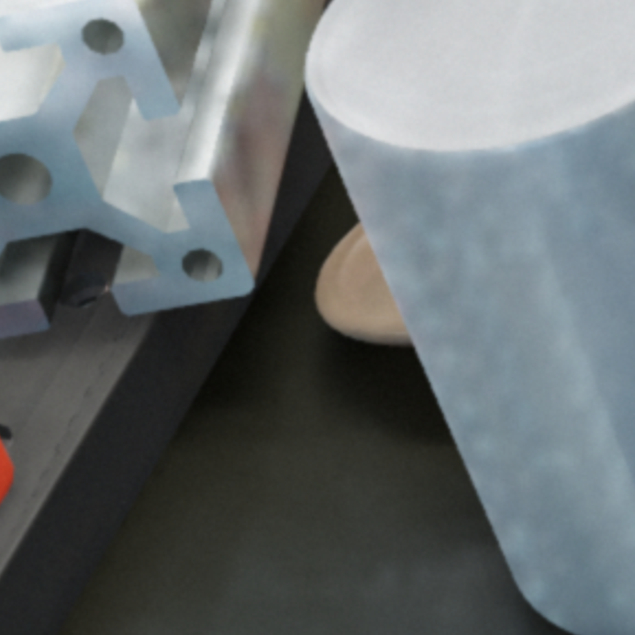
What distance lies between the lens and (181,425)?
0.429 m

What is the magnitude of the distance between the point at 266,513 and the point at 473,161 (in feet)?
0.269

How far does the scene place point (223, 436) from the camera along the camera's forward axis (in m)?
0.425

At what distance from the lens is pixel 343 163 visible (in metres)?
0.354

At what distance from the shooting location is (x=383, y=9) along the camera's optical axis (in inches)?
14.28

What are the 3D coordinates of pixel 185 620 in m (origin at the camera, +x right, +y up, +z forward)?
(-0.014, -0.031, 0.402)

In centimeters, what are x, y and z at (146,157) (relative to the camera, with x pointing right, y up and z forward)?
(-1.8, 1.7, 42.5)

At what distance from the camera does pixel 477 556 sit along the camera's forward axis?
1.296ft

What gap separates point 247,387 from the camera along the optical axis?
0.431 m

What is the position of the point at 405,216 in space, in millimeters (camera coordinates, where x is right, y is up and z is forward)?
(8, 9, 350)

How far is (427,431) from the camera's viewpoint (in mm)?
414

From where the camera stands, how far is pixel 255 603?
1.315ft

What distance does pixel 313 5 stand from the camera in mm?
456

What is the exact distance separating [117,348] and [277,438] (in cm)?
2.0
